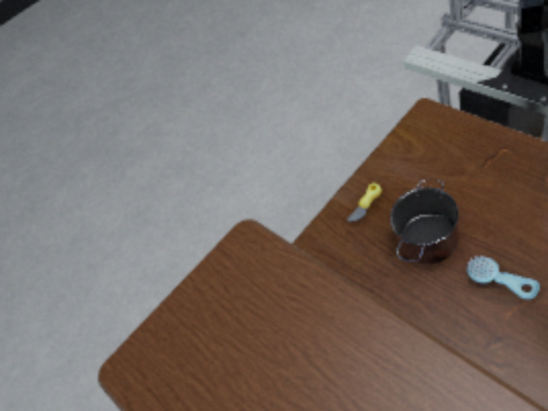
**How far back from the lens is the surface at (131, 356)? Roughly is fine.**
Approximately 59 centimetres.

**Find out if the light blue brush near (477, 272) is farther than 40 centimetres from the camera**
Yes.

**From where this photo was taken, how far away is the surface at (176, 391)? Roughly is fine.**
Approximately 54 centimetres.

